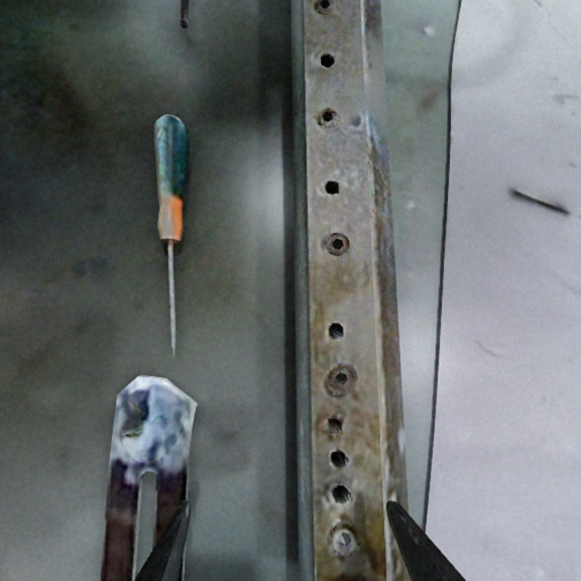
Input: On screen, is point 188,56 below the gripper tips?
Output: No
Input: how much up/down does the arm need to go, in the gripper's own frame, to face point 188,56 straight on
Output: 20.5cm up
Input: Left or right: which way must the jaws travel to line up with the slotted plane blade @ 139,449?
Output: Left
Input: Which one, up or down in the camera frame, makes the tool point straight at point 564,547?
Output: Down
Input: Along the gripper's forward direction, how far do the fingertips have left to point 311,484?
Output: Roughly 1.3cm
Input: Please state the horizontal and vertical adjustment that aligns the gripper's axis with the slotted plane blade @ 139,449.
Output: 7.3cm to the left; 2.0cm down
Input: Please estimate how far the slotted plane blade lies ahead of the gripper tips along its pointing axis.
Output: Roughly 4.0cm
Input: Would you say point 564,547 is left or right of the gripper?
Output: Right
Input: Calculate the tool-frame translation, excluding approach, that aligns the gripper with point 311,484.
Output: 1.1cm to the right; 1.1cm down
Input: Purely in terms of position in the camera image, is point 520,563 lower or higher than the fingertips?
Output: Lower
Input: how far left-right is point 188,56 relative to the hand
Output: 5.7cm to the left
